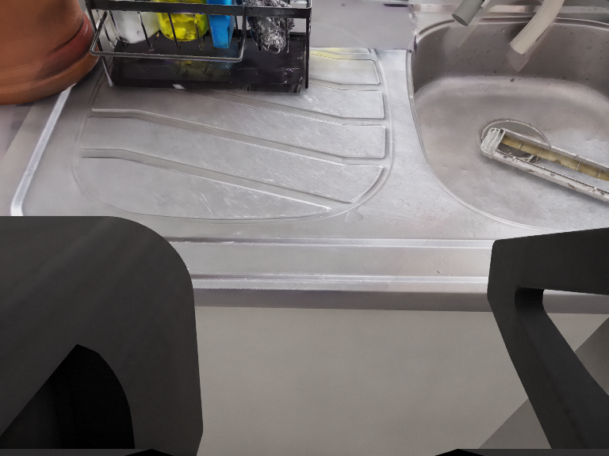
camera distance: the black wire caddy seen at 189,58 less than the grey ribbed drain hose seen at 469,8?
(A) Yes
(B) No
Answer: (A)
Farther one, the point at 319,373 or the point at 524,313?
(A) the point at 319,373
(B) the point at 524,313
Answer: (A)
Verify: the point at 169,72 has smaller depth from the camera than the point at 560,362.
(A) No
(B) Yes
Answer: (A)
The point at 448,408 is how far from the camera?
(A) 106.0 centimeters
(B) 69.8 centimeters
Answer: (B)
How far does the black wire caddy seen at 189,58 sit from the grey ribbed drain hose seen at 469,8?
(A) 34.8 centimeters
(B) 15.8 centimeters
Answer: (A)
